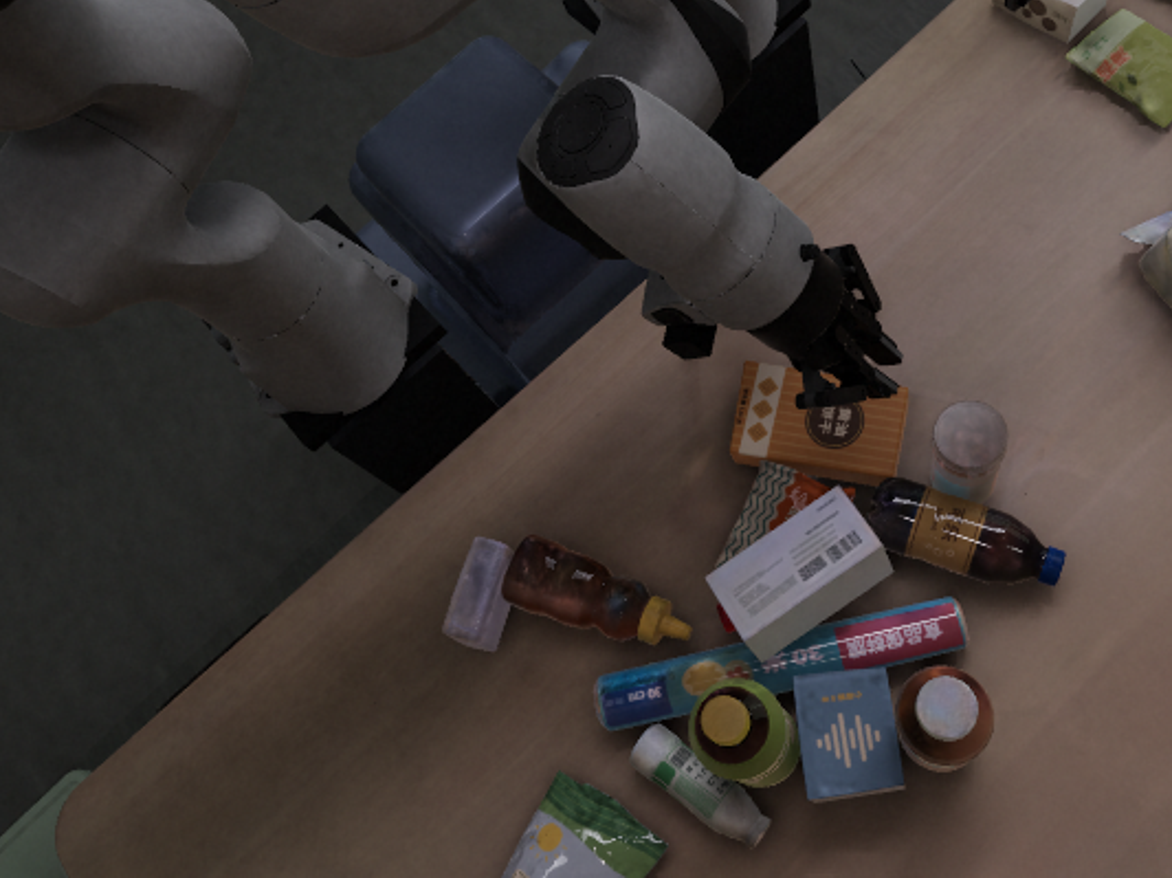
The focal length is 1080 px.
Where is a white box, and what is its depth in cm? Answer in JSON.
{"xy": [810, 579], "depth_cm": 80.0}
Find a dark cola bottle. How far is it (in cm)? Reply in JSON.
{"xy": [922, 524], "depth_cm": 84.3}
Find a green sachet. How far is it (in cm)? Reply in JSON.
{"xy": [1157, 62], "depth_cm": 99.9}
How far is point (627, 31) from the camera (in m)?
0.673
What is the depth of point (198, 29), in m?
0.731
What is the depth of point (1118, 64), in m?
1.002
